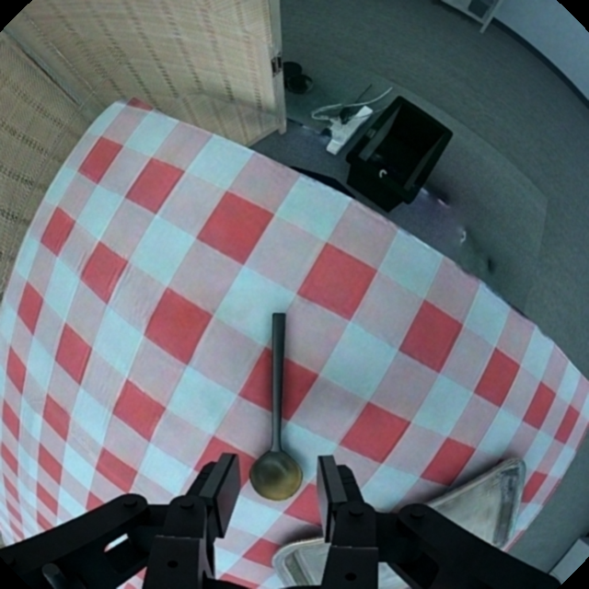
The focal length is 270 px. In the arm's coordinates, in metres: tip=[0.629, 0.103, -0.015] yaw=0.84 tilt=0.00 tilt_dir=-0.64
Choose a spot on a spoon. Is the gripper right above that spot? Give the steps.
Spoon: pixel (271, 484)
Spot straight below the gripper: (283, 418)
Error right in the image ~ -0.009 m
Error up in the image ~ -0.053 m
Image right, in the arm's axes = (cos(yaw), sin(yaw)) = (cos(0.84), sin(0.84)) = (0.667, 0.745)
Image up, in the arm's axes = (-sin(yaw), cos(yaw)) = (-0.745, 0.667)
Move = error right * image right + error up * image up = -0.009 * (0.667, 0.745) + (-0.053) * (-0.745, 0.667) = (0.033, -0.042) m
Target = tip + move = (0.629, 0.103) + (0.033, -0.042) = (0.662, 0.061) m
Distance to move = sqrt(0.033**2 + (-0.042)**2) = 0.053 m
Lined up (within 0.02 m)? 0.053 >= 0.02, so no
